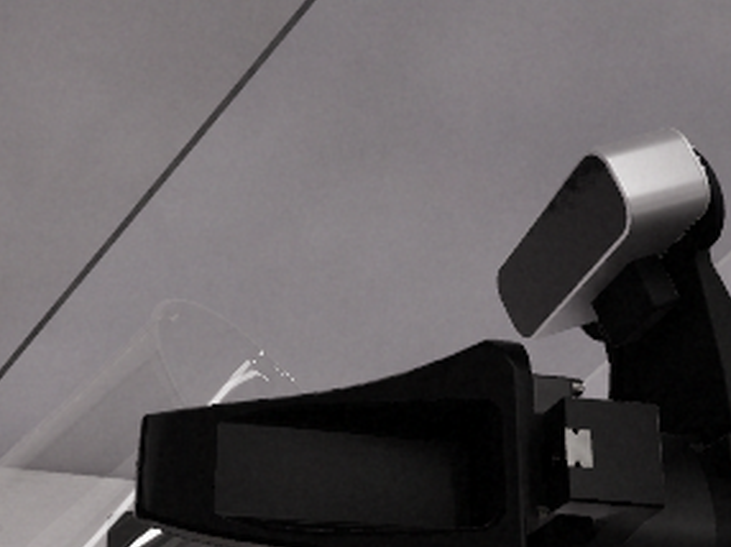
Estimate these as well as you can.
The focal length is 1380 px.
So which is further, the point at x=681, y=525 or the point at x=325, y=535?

point at x=681, y=525

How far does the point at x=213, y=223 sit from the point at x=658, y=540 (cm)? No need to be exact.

36

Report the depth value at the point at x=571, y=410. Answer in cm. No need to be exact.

25

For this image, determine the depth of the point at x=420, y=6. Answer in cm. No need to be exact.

57

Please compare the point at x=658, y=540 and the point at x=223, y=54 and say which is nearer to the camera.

point at x=658, y=540

